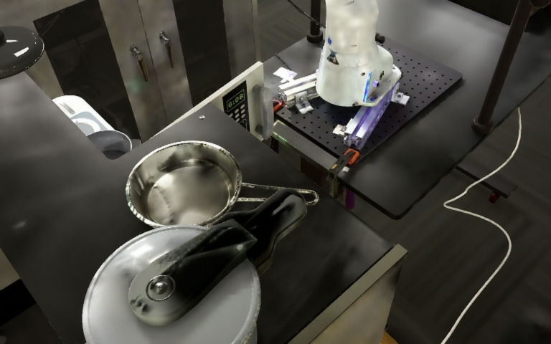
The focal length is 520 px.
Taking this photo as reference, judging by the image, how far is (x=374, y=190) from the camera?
1140mm

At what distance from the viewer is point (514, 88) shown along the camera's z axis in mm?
1359

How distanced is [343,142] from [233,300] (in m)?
0.882

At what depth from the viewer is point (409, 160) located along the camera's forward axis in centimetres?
119.9

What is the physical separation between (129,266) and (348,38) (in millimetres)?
831

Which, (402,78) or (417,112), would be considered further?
(402,78)

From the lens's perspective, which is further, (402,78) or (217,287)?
(402,78)

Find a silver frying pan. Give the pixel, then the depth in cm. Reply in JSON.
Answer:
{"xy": [179, 178], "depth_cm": 58.2}

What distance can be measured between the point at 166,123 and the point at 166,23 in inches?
15.75

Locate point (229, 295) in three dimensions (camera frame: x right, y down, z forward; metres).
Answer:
(-0.034, 0.091, 0.383)

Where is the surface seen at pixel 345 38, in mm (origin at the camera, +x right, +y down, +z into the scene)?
(149, -284, 1105)

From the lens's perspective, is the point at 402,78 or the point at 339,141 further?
the point at 402,78

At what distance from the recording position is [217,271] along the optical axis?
38.1 cm

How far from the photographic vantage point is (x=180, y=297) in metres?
0.368

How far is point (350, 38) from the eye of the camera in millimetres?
1102

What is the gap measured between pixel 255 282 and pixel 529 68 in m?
1.291

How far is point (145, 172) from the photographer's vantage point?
572mm

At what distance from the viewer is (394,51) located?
145.6 centimetres
